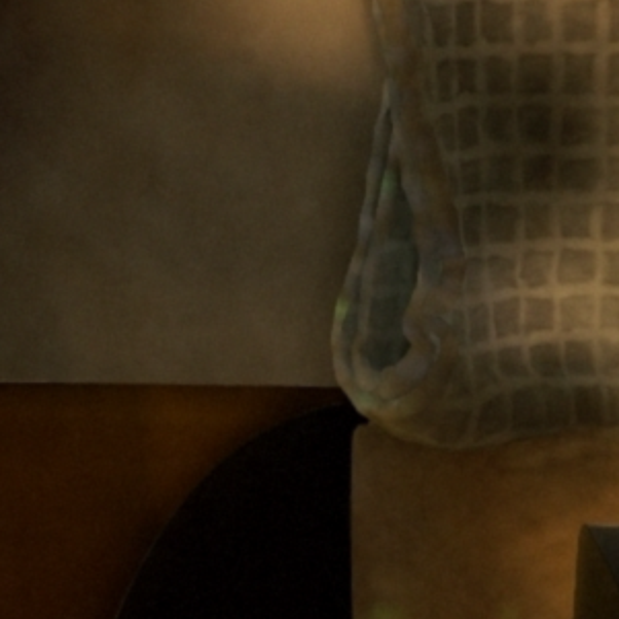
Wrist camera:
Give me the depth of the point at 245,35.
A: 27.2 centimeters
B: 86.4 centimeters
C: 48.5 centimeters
A
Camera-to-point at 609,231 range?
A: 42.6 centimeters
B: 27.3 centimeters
B
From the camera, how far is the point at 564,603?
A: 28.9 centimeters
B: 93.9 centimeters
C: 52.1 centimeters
A
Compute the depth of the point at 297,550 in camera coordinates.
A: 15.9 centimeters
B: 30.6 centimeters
B
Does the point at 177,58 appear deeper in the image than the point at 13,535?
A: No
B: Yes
A
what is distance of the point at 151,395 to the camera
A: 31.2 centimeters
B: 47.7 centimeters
A
